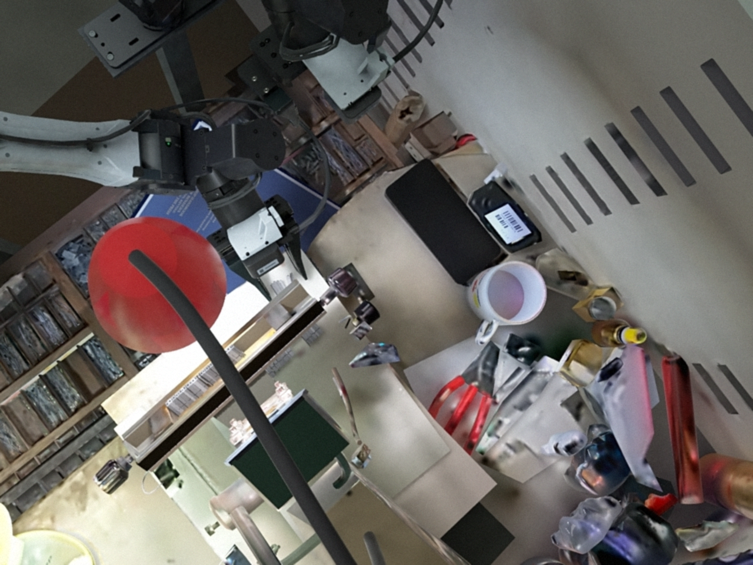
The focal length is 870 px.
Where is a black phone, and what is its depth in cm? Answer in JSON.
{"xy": [412, 193], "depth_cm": 120.2}
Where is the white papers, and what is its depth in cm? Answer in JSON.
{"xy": [539, 419], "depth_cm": 120.9}
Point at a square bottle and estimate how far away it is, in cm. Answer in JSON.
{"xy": [600, 308], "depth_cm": 111.9}
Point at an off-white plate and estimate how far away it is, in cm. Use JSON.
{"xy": [426, 498], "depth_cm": 108.3}
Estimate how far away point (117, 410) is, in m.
1.046
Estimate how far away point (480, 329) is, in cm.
118.3
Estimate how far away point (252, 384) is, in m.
0.936
